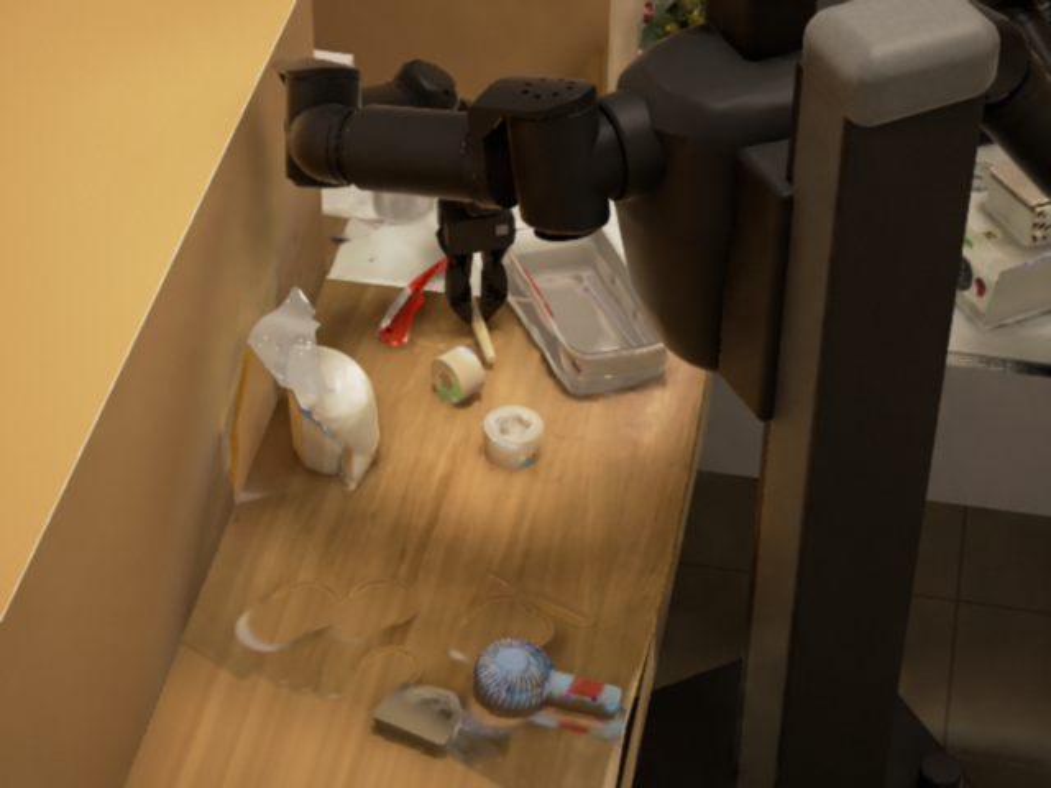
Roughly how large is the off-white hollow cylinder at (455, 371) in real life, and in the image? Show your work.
Actual span ~ 5.5 cm
Edges: (446, 353), (469, 395)
Span in pixels = sqrt((469 - 446)**2 + (395 - 353)**2) = 48 px
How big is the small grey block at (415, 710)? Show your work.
Actual span ~ 8.1 cm
Edges: (384, 699), (458, 727)
Span in pixels = sqrt((458 - 384)**2 + (727 - 699)**2) = 79 px
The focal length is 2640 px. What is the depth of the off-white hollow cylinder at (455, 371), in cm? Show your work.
Distance = focal length * actual span / span in pixels = 2640 * 5.5 / 48 = 302.5 cm
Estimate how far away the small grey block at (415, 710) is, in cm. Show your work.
Distance = focal length * actual span / span in pixels = 2640 * 8.1 / 79 = 270.7 cm
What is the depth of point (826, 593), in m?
2.664
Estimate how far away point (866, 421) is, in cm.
252.7
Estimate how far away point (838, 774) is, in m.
2.873
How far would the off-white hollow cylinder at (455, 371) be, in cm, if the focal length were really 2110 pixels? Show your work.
Distance = focal length * actual span / span in pixels = 2110 * 5.5 / 48 = 241.8 cm
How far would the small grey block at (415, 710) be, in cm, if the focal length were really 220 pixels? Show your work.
Distance = focal length * actual span / span in pixels = 220 * 8.1 / 79 = 22.6 cm
